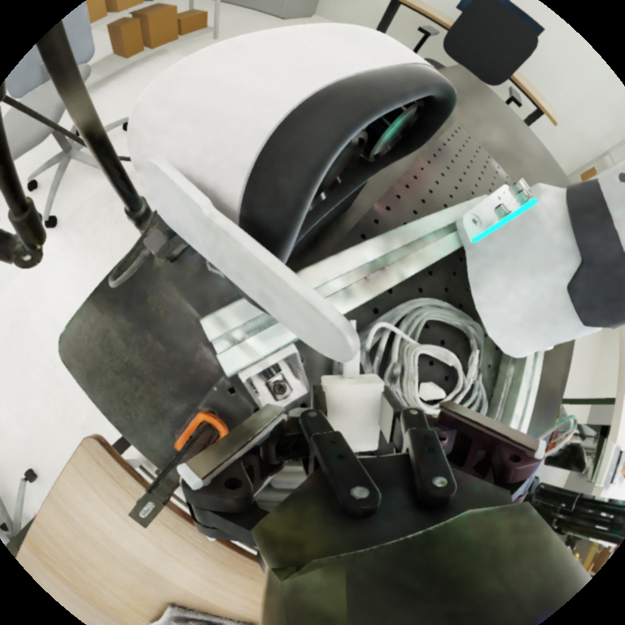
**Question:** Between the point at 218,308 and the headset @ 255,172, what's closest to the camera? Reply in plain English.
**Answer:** Closer: the headset @ 255,172

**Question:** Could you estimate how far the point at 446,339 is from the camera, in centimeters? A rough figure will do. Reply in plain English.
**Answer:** 24cm or so.

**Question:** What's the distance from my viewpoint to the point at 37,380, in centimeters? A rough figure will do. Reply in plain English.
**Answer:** Close to 66cm.

